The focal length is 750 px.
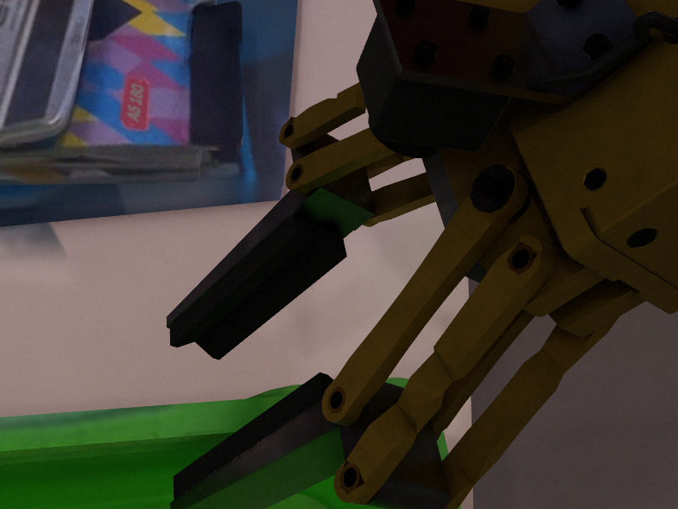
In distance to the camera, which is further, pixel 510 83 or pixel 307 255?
pixel 307 255

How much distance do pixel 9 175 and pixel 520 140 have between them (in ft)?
1.161

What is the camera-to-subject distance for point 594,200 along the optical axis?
13.3cm

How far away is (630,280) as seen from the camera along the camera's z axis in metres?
0.144

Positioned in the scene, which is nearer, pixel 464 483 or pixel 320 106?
pixel 464 483

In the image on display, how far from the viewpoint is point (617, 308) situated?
0.154m

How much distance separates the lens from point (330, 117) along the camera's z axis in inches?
8.41

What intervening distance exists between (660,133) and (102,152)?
35.0cm

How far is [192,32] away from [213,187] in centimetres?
10.2

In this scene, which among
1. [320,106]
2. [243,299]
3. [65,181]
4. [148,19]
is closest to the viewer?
[320,106]

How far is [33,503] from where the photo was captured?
28.0 cm

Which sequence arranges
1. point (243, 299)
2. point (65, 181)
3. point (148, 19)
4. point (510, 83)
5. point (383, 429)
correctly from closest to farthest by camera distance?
point (510, 83) < point (383, 429) < point (243, 299) < point (65, 181) < point (148, 19)

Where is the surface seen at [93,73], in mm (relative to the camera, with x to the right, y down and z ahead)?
(-148, -110, 451)

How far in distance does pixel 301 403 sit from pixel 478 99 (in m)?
0.090

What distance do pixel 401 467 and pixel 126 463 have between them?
12.8 cm

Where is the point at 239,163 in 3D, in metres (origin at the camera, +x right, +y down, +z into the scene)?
(-0.061, -0.056, 0.463)

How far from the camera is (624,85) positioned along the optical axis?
0.137 m

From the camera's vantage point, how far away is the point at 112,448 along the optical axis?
9.94 inches

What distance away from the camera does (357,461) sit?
16.2 cm

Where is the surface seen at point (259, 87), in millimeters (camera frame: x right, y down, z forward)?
(-53, -111, 499)

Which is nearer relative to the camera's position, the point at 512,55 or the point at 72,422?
the point at 512,55

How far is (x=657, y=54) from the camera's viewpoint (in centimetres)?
13.3

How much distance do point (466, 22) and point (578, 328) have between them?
6.7 centimetres
